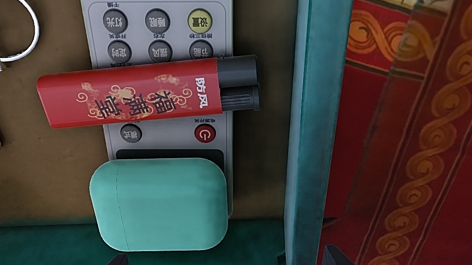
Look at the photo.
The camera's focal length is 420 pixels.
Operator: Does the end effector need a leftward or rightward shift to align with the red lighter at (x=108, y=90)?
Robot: Going by the photo, left.
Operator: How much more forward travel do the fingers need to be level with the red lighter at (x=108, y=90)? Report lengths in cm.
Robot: 4.4 cm from the fingertips.
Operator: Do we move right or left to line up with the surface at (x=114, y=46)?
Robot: For the surface at (x=114, y=46), it's left.
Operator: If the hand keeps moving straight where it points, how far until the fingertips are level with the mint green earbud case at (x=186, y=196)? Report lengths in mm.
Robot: Close to 32 mm.
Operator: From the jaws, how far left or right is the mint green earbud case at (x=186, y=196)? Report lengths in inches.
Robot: Roughly 0.6 in to the left for the mint green earbud case at (x=186, y=196).
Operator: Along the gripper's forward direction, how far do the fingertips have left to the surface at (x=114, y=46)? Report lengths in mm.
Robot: I'd say 54 mm.
